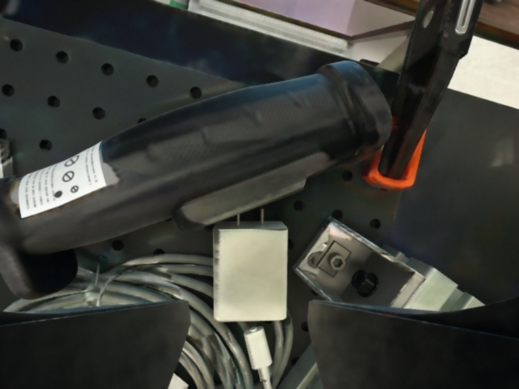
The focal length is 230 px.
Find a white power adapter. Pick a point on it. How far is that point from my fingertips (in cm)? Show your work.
Where the fingertips would meet: at (249, 310), depth: about 9.4 cm
White power adapter: at (254, 278), depth: about 11.6 cm
Forward = object depth - fingertip depth = 11.6 - 9.4 = 2.2 cm
Right of the fingertips: about 0.2 cm
Down from the fingertips: about -0.5 cm
Distance = sqrt(forward^2 + right^2 + down^2) = sqrt(2.2^2 + 0.2^2 + (-0.5)^2) = 2.3 cm
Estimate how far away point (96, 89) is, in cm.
13.4
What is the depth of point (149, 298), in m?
0.12
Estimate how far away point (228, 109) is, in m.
0.10
